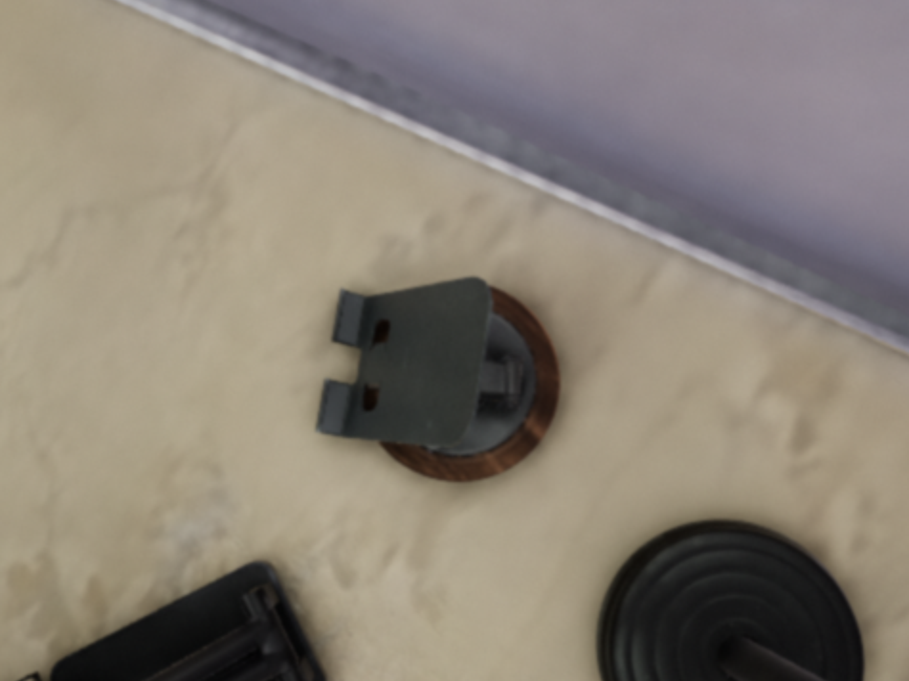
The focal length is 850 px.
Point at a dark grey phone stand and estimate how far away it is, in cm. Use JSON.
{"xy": [462, 370], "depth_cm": 32.5}
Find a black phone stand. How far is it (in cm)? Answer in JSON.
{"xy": [196, 670], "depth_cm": 35.0}
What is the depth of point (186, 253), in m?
0.42
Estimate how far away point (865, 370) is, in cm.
39.2
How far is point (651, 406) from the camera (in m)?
0.40
